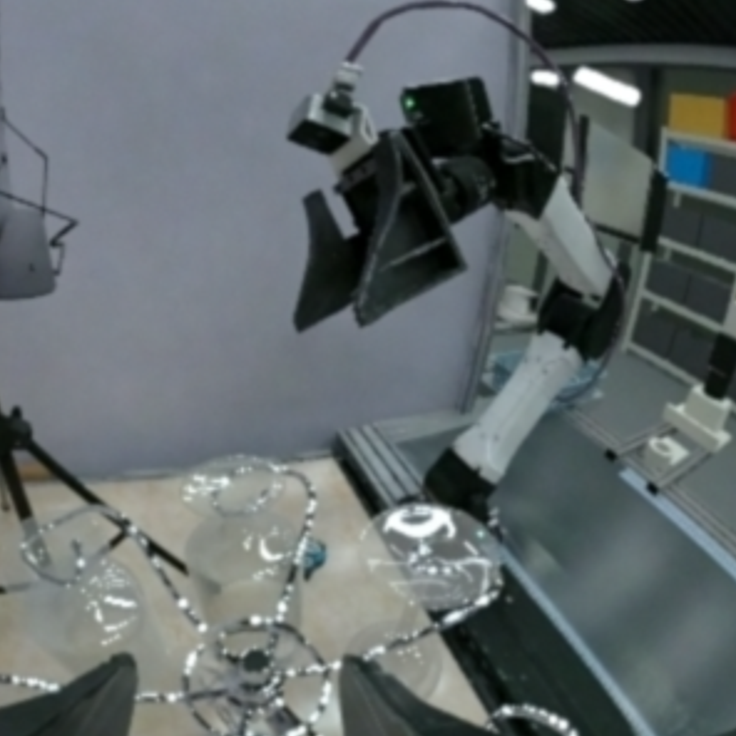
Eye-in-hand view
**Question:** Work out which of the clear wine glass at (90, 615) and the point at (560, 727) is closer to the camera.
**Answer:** The point at (560, 727).

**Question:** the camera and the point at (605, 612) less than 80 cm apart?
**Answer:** Yes.

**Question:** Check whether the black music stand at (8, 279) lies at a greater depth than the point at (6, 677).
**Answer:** Yes.

